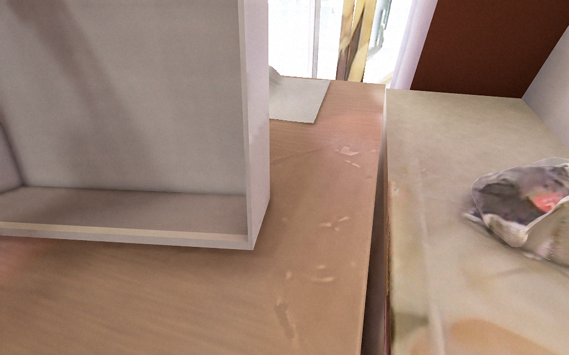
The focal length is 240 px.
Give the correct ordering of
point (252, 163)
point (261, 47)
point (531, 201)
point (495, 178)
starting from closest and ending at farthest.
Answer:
point (252, 163) < point (261, 47) < point (531, 201) < point (495, 178)

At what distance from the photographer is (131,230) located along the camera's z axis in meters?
0.296

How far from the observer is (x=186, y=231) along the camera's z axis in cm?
29.6

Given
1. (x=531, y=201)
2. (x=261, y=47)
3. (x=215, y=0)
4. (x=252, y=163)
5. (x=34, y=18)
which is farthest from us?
(x=531, y=201)

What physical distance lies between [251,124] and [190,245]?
15.8 cm

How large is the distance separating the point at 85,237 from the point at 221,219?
160 millimetres

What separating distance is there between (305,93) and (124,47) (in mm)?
478

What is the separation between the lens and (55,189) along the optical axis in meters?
0.410

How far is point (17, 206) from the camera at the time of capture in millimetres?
352

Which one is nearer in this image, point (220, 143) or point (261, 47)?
point (261, 47)

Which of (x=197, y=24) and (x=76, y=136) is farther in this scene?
(x=76, y=136)

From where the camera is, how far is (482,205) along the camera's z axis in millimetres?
445

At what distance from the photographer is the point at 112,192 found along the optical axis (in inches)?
15.92

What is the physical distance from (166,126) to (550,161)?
0.691 meters

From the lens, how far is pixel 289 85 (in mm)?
765

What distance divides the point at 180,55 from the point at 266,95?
0.428ft

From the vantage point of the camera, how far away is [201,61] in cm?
33.7

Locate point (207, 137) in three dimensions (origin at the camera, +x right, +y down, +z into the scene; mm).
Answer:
(-117, -61, 373)

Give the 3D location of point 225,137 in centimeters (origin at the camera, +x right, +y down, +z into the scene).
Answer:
(-8.9, -6.0, 37.1)

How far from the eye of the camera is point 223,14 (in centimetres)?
31.6

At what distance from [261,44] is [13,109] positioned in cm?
41.2

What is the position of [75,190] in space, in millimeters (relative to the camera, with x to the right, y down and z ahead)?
(-350, 22, 409)

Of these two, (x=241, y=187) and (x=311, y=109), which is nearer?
(x=241, y=187)
